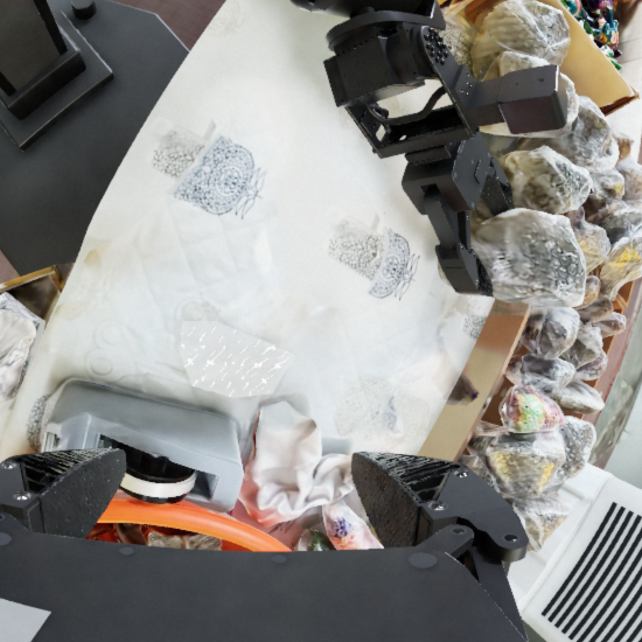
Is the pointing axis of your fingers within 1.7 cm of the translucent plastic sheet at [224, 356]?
no

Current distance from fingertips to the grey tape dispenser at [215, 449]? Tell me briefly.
About 21 cm.

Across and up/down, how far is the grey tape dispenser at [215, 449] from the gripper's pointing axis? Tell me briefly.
It's 3 cm left and 7 cm down.

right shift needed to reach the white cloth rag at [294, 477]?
yes

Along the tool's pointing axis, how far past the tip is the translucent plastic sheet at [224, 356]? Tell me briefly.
About 26 cm, forward only.

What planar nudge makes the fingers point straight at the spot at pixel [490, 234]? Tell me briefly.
Slide 26 cm right and 14 cm up.

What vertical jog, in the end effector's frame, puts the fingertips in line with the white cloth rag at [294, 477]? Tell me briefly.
The gripper should go 12 cm down.

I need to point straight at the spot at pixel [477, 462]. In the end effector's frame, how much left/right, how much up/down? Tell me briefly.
Go 26 cm right and 12 cm down.

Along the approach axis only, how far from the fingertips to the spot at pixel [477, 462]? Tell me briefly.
25 cm or so.

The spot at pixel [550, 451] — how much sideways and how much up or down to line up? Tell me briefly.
About 34 cm right and 10 cm down.

